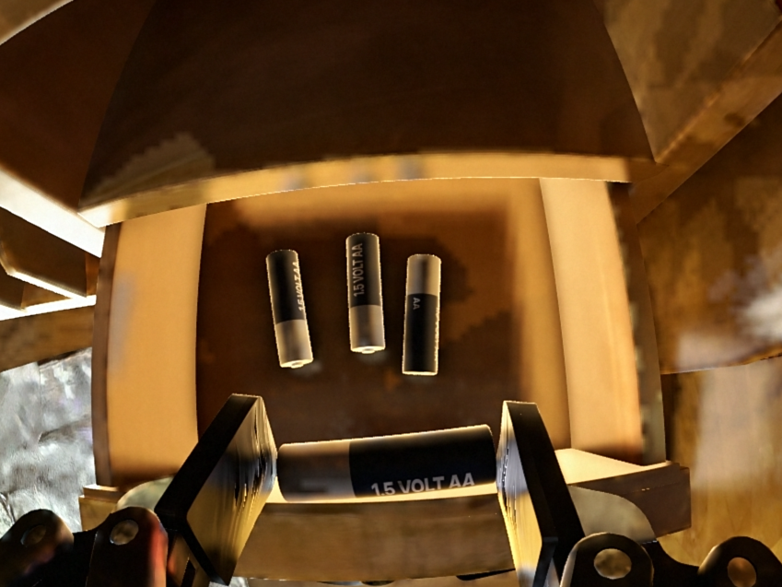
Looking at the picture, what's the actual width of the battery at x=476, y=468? My estimate is 1.4 cm.
